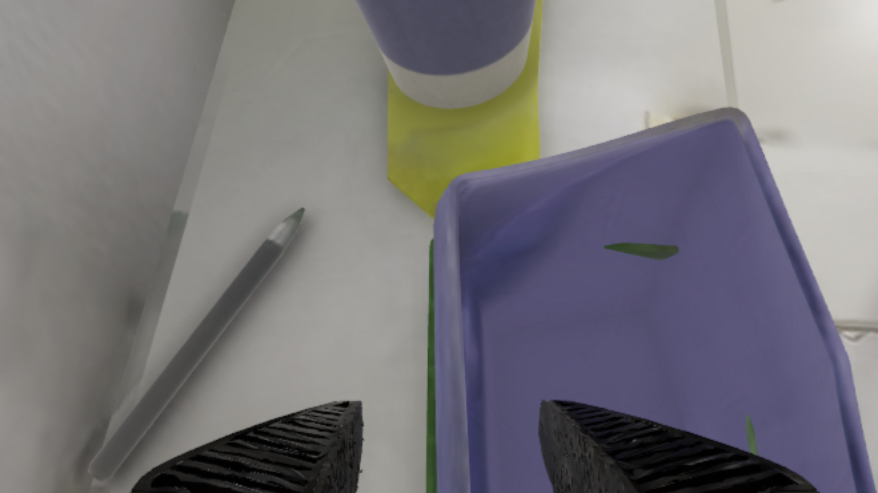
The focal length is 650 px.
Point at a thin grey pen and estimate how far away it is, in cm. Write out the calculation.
Pixel: (287, 232)
Edge pixels: (94, 477), (303, 209)
Apparent size = sqrt((303 - 94)^2 + (477 - 209)^2) = 340 px
Real size: about 12.8 cm
Depth = focal length * real size / apparent size = 650 * 12.8 / 340 = 24.5 cm
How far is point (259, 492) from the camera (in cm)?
8.9
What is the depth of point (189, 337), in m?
0.250
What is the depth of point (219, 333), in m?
0.254
